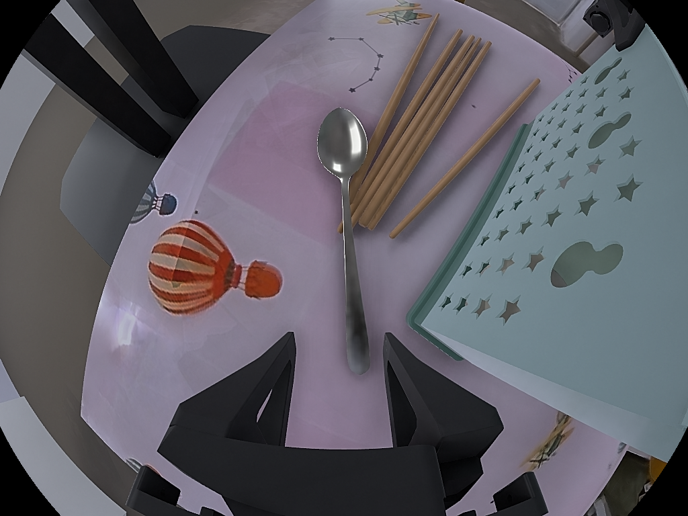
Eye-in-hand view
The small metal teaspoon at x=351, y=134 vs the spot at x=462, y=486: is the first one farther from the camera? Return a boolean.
true
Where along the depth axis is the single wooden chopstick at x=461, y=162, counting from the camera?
16 cm
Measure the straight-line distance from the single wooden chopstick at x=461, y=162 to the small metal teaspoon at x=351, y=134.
8 cm
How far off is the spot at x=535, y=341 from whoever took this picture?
5 cm
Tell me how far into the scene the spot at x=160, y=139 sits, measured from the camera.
38 cm
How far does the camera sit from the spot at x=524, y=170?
12 cm
